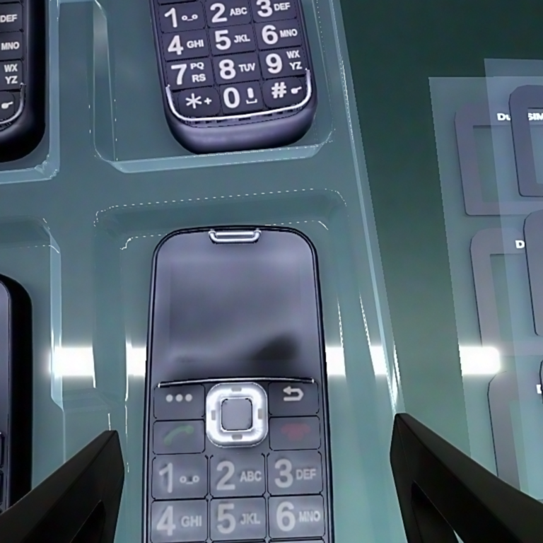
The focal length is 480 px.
Range to the phone at pixel (271,460) (m)? Answer in JSON. Answer: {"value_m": 0.134}
The spot at pixel (67,499) is how far from the camera (m)? Answer in JSON. Answer: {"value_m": 0.081}
The spot at pixel (492,479) vs the spot at pixel (267,110), which is nearer the lens? Answer in JSON. Answer: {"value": "spot at pixel (492,479)"}
How far from the camera would you say the spot at pixel (283,432) is (m)? Answer in JSON. Answer: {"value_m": 0.136}
